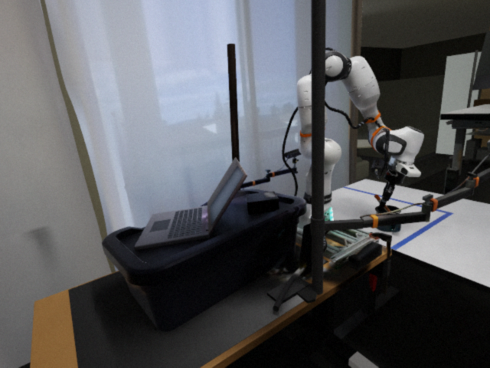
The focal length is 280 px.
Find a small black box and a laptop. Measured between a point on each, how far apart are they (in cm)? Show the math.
Small black box: at (258, 202), depth ~ 100.7 cm
Laptop: at (160, 225), depth ~ 98.2 cm
Difference in the image plane ~ 35.8 cm
Depth difference = 100.7 - 98.2 = 2.5 cm
Straight-line distance = sqrt(difference in the image plane**2 + depth difference**2) = sqrt(35.8**2 + 2.5**2) = 35.9 cm
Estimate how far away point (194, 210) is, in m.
1.096
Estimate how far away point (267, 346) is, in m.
1.315
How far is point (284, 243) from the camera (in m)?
1.029
